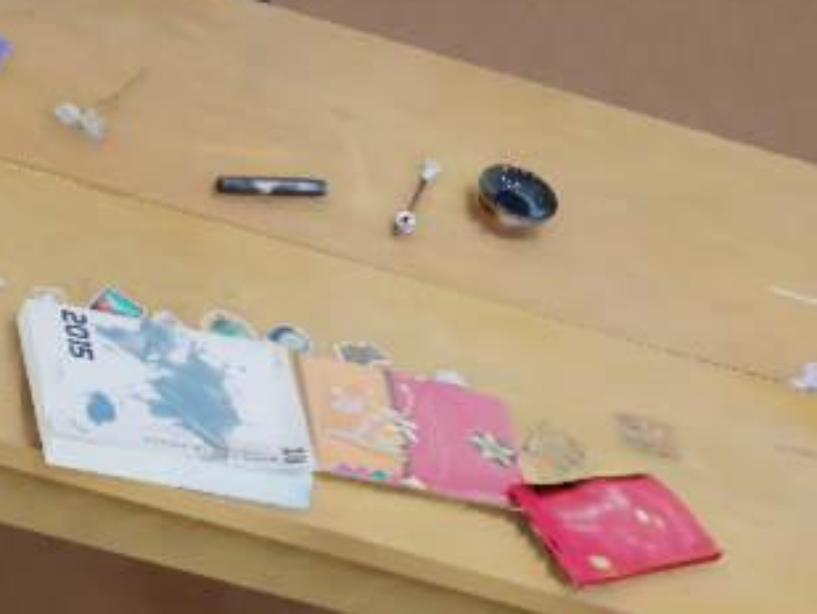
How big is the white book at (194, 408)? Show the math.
Physical size ≈ 28.4 cm
Opposite edges: (29, 379), (306, 429)
Size in pixels = √((306 − 29)² + (429 − 379)²) = 281 px
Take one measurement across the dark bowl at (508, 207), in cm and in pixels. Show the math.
Physical size ≈ 9.1 cm
Opposite edges: (476, 185), (555, 212)
Size in pixels = √((555 − 476)² + (212 − 185)²) = 83 px
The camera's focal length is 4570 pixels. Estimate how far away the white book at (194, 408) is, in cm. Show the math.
Distance = focal length × physical size ÷ size in pixels = 4570 × 28.4 ÷ 281 = 461.9 cm
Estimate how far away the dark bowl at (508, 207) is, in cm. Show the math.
Distance = focal length × physical size ÷ size in pixels = 4570 × 9.1 ÷ 83 = 501.0 cm
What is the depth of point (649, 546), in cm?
460.1
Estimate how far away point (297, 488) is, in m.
4.46
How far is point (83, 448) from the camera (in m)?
4.38
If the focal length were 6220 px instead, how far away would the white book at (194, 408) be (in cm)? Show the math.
Distance = focal length × physical size ÷ size in pixels = 6220 × 28.4 ÷ 281 = 628.6 cm
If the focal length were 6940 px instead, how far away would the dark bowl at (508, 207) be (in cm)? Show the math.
Distance = focal length × physical size ÷ size in pixels = 6940 × 9.1 ÷ 83 = 760.9 cm
